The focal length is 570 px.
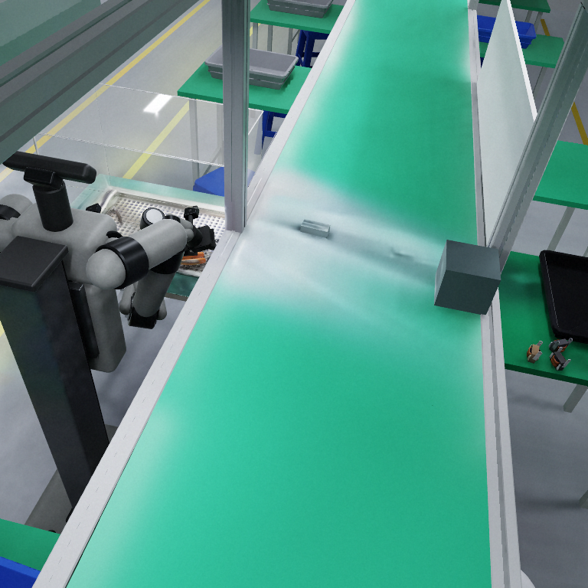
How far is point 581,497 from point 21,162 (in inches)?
85.43

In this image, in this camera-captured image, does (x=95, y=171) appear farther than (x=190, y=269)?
No

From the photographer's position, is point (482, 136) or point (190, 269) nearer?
point (482, 136)

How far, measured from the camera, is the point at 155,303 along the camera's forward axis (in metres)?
1.371

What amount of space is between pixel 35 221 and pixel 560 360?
142.4 centimetres

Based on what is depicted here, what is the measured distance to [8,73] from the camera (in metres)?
0.442

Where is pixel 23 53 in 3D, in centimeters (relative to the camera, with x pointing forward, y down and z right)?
(47.3, -19.9, -22.4)

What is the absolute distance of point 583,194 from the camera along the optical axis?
7.948ft

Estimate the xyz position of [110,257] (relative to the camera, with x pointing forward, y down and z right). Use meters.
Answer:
(1.110, -0.071, -0.356)

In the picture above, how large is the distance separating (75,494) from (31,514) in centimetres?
32.2

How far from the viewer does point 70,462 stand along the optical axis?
1.450 m

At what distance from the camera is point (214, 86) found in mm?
2935

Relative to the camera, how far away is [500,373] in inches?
40.05

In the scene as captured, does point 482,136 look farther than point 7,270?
Yes

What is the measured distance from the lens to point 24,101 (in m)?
0.430

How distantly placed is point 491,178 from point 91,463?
48.53 inches

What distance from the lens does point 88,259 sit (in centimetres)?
116.4
